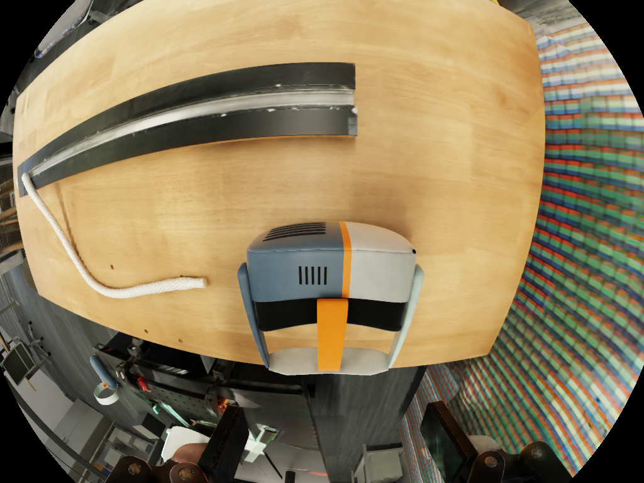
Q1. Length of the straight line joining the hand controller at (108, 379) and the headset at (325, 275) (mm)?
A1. 715 mm

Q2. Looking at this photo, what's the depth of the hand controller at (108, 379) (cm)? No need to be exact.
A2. 38 cm

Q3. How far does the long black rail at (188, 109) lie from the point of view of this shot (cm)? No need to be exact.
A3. 18 cm

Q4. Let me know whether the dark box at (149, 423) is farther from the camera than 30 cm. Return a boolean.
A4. True

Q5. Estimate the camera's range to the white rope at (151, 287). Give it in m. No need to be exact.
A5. 0.28 m

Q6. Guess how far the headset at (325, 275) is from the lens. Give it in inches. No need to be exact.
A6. 7 in

